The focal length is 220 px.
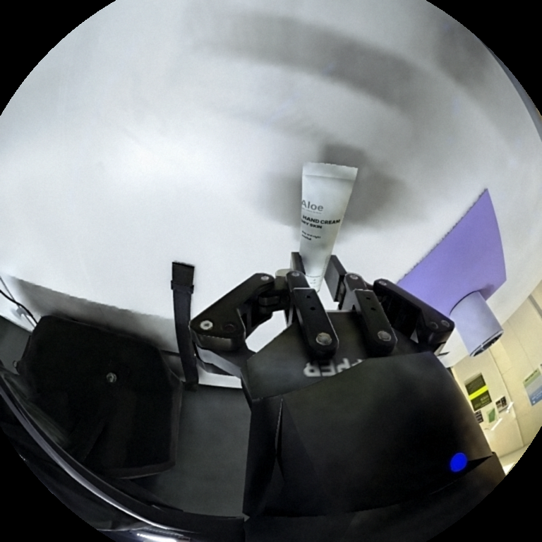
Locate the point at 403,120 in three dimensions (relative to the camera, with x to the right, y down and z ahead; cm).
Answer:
(10.8, -12.3, 12.1)

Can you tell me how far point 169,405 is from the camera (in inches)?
11.39

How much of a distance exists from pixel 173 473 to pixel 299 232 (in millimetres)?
539

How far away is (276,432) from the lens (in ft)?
0.135

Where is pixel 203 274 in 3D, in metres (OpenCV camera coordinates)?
(-0.072, 0.003, 0.223)

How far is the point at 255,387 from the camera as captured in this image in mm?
63

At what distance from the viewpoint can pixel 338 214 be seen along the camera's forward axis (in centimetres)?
13.1

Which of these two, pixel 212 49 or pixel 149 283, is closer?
pixel 212 49

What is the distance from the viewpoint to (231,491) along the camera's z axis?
28.6 centimetres

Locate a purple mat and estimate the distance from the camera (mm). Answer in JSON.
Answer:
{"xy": [479, 245], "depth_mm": 207}

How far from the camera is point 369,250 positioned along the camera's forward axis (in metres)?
0.212

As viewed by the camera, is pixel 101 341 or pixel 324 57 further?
pixel 101 341

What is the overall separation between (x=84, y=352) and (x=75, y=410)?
100 mm

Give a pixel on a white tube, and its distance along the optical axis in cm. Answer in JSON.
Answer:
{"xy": [316, 228], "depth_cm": 13.7}

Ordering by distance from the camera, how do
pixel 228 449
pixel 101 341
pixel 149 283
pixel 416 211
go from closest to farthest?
pixel 416 211 → pixel 149 283 → pixel 101 341 → pixel 228 449

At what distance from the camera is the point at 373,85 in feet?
0.344

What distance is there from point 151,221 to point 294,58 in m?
0.180

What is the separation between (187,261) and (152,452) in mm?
319

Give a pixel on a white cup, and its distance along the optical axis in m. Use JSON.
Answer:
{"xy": [474, 318], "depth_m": 0.255}

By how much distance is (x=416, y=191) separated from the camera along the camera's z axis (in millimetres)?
165
